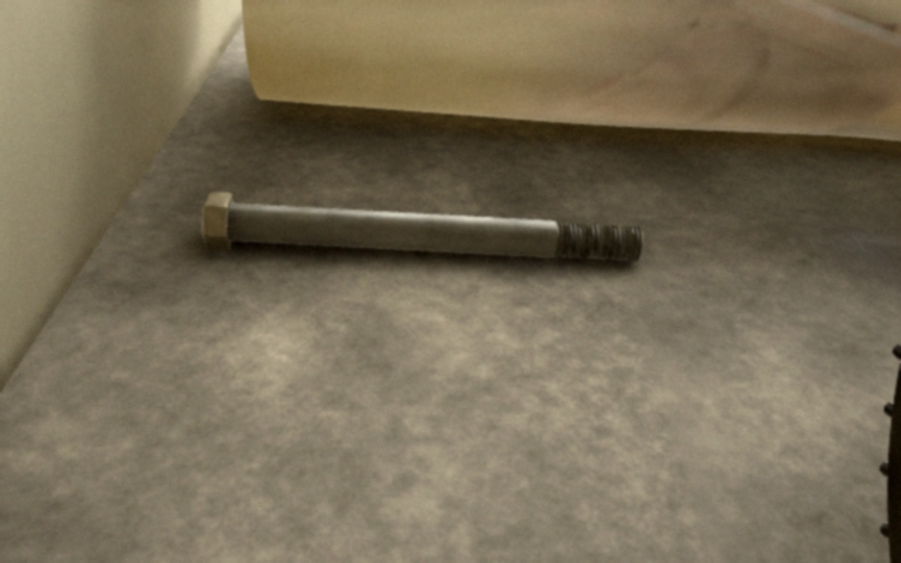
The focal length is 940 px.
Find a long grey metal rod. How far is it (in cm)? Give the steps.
Location: (579, 241)
Edge pixels: (201, 220), (643, 232)
Size in the image = √((643 − 201)² + (232 − 220)²) = 442 px
Actual size ≈ 24.1 cm
Depth = focal length × actual size / size in the image = 940 × 24.1 / 442 = 51.3 cm
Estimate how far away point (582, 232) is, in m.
0.52
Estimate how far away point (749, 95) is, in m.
0.61
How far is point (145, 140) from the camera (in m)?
0.64
